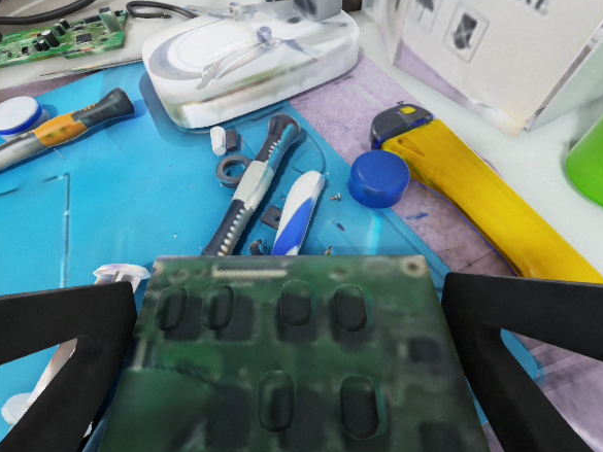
Of the white stereo microscope near column 179, row 66 and the black cord near column 34, row 18, the one with the larger depth is the black cord.
The distance of the green circuit board near column 44, row 42 from the black cord near column 34, row 18 is about 67 mm.
Relative to the camera, the surface at column 163, row 64 sits at a depth of 191 mm.
Of the two, the green circuit board near column 44, row 42 and the yellow utility knife near column 429, row 155, the farther is the green circuit board.
In camera coordinates, the surface at column 593, row 429 has a depth of 107 mm.
Relative to the camera, the surface at column 387, row 333 sits at a depth of 70 mm.
From the viewpoint, the surface at column 555, row 92 is farther than the surface at column 570, row 379 by approximately 64 mm.
